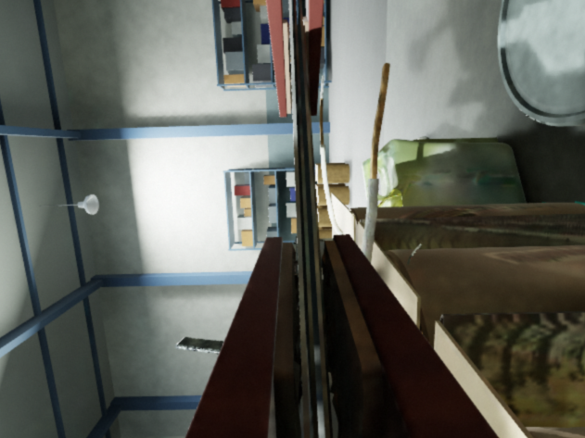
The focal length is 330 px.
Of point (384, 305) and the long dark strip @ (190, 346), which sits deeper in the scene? the long dark strip @ (190, 346)
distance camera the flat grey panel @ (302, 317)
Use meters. 0.033 meters
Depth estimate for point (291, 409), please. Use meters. 0.033 meters
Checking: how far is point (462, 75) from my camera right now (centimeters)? 128.4 centimeters
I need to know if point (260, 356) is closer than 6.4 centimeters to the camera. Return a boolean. true
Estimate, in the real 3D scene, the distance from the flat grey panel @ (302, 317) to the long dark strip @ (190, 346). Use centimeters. 45.4 centimeters
